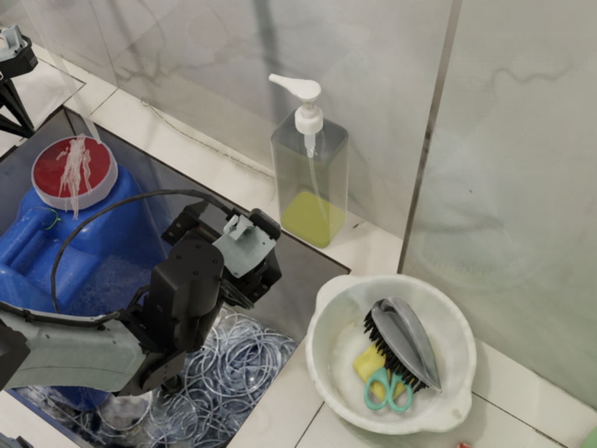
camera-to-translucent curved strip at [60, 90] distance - 1.03 m
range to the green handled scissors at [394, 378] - 0.87 m
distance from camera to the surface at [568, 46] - 0.52 m
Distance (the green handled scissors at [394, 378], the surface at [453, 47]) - 0.45 m
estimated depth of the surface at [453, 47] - 0.59 m
